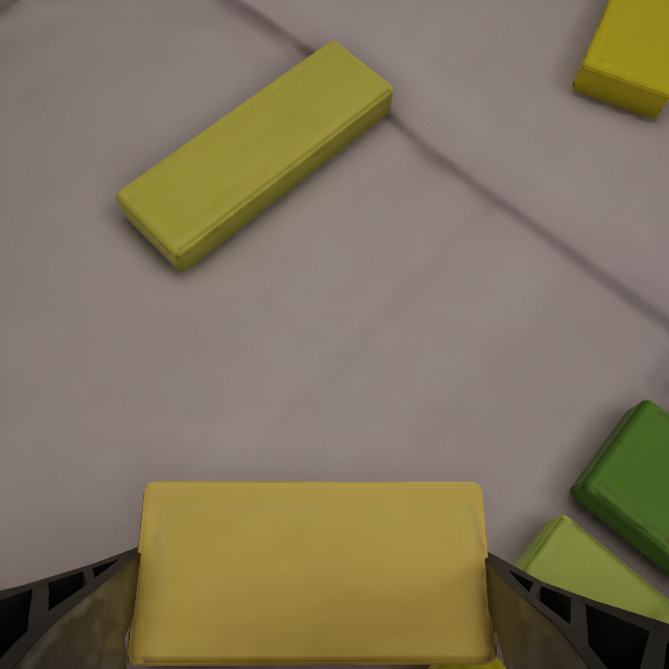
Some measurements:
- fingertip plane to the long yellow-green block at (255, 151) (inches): 4
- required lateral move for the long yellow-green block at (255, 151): left
